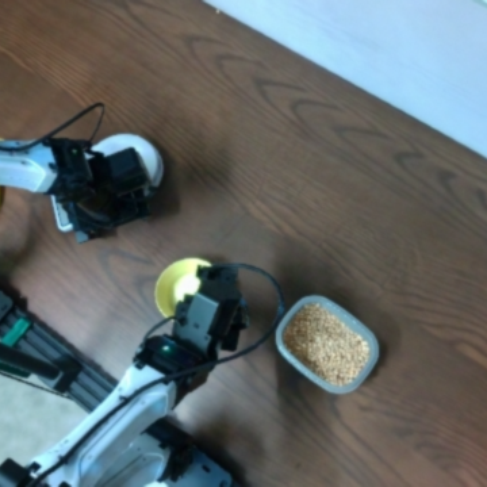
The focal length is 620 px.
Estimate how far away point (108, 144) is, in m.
1.212
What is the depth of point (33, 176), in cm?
87.7
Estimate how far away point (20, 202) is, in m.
1.220
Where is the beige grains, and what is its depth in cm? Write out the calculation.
Location: (338, 325)
Edge pixels: (327, 318), (353, 340)
Size in the image = √((353 − 327)² + (340 − 318)²) = 34 px
Real size ≈ 5.8 cm
Distance = focal length × real size / size in the image = 620 × 5.8 / 34 = 105.8 cm
